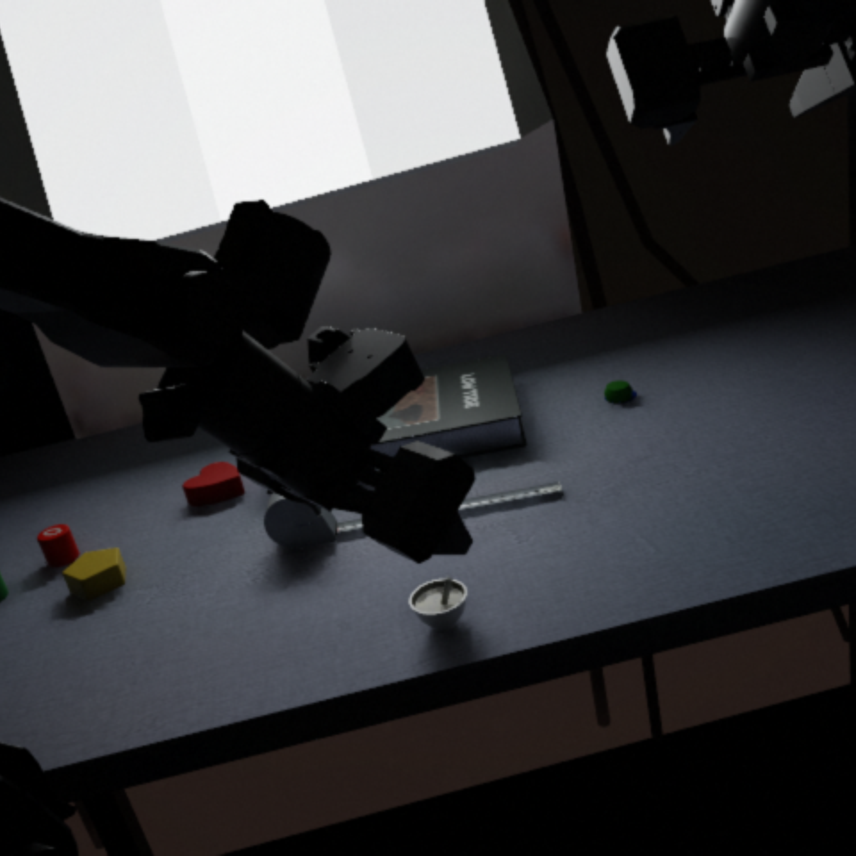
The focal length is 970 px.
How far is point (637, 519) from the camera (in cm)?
75.9
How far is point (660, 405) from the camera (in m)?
0.932
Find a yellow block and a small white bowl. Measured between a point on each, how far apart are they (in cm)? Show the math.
Yellow block: pixel (107, 575), depth: about 80.6 cm
Small white bowl: pixel (437, 614), depth: about 65.7 cm
Offset in the image plane: about 27.6 cm
Depth offset = 80.6 - 65.7 = 14.9 cm
Distance = sqrt(offset in the image plane^2 + depth offset^2) = sqrt(27.6^2 + 14.9^2) = 31.4 cm
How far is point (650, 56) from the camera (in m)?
0.572
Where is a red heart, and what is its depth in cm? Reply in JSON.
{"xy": [227, 477], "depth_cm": 92.2}
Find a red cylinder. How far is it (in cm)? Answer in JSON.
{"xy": [63, 539], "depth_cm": 86.1}
